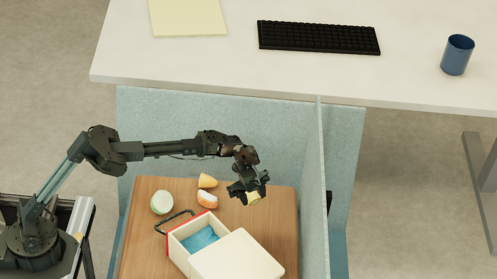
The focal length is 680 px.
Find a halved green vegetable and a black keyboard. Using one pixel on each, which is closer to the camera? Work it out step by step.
Halved green vegetable: at (158, 206), depth ≈ 157.3 cm
Black keyboard: at (318, 39), depth ≈ 200.5 cm
Compare the depths: 157.3 < 200.5
Closer: halved green vegetable
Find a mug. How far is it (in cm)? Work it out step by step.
Position in the image: (451, 55)
Edges: (449, 75), (464, 34)
Size in the image = √((464 − 449)² + (75 − 34)²) = 44 px
True size ≈ 12.2 cm
Depth = focal length × true size / size in the image = 680 × 12.2 / 44 = 188.5 cm
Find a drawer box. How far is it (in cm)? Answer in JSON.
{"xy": [243, 264], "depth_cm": 141.5}
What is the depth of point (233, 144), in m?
1.388
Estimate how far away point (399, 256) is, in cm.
247.9
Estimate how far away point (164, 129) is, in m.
1.700
